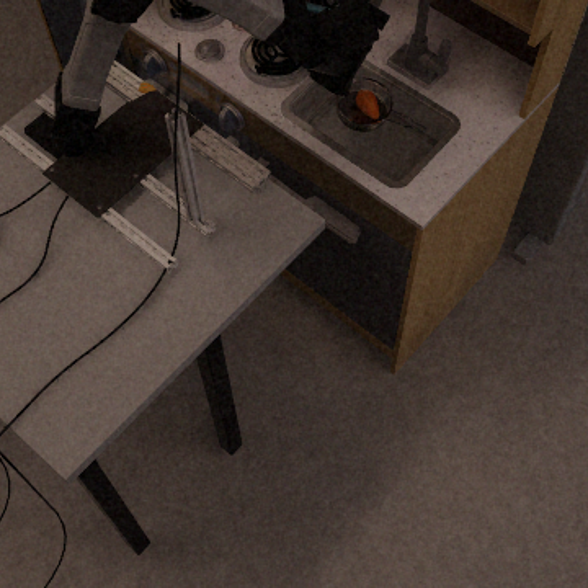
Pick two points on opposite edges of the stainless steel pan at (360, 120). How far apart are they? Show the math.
True size: about 7.4 cm
Edge pixels: (361, 132), (392, 101)
Size in pixels = sqrt((392 - 361)^2 + (132 - 101)^2) = 44 px
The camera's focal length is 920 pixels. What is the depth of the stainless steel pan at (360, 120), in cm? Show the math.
Depth = focal length * true size / size in pixels = 920 * 7.4 / 44 = 154.7 cm
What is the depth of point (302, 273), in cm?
194.1
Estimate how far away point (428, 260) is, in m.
1.616
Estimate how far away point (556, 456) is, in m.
1.896
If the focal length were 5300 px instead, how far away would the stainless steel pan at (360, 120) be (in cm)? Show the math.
Depth = focal length * true size / size in pixels = 5300 * 7.4 / 44 = 891.4 cm
